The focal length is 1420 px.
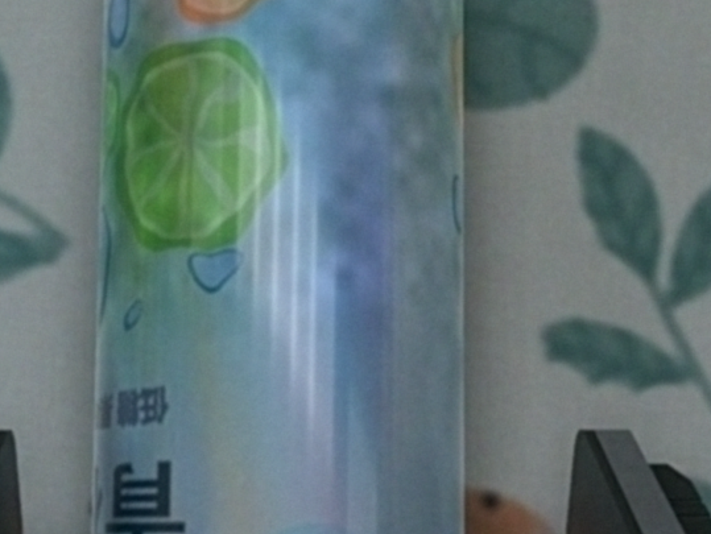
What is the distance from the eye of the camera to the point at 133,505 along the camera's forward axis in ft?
0.630

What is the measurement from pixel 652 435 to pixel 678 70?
6.5cm

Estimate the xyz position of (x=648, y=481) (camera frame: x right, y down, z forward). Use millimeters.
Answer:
(38, 28, 184)

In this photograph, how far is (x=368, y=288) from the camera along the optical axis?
7.65 inches

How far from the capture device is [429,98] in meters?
0.207

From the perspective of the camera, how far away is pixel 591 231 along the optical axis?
253 mm

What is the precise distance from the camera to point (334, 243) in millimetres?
193

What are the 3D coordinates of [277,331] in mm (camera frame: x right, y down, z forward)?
(-10, 9, 190)

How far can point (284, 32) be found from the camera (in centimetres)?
19.8

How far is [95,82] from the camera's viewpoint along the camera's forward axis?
254mm

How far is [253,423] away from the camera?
187mm

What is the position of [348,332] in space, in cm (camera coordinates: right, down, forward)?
(-0.1, 0.9, 19.2)

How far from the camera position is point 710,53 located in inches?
10.24

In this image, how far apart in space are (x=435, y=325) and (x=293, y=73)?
0.131ft
